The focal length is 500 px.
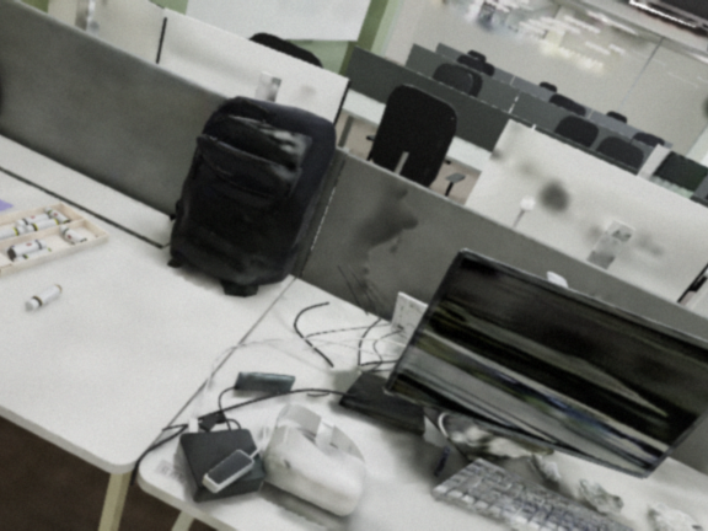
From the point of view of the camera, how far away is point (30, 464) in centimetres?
148.8

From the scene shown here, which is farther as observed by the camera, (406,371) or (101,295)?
(101,295)

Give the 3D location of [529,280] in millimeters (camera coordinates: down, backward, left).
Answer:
(28, -919, -319)

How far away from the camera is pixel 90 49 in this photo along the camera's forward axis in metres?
1.387

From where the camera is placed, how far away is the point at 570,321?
0.949m

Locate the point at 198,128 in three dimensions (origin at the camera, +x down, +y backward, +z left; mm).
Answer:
(-380, -1398, 430)

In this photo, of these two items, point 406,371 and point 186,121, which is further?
point 186,121

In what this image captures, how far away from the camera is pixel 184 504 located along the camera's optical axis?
815 millimetres

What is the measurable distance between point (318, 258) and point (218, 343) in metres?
0.429

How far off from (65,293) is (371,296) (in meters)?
0.774

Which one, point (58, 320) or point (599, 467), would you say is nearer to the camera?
point (58, 320)

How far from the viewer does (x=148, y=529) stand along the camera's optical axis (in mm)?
1455

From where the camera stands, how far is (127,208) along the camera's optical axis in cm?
147.3

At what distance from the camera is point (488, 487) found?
1048 mm

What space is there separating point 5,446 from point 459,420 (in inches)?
52.52

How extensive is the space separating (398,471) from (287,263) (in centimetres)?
61.8

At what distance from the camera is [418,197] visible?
1315mm
